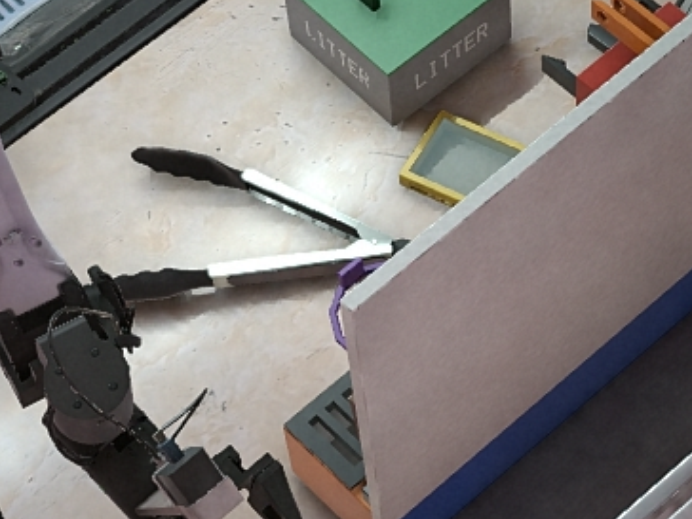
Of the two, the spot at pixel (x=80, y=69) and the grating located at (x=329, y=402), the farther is the spot at pixel (x=80, y=69).
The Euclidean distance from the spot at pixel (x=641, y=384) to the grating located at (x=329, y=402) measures 23 cm.
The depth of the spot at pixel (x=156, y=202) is 194 cm.
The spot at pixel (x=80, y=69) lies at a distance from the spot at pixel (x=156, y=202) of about 16 cm.
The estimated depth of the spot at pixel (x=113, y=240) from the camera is 192 cm.
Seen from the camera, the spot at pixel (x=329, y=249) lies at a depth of 190 cm.
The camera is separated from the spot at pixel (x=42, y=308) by 165 cm.
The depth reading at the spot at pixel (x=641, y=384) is 178 cm.
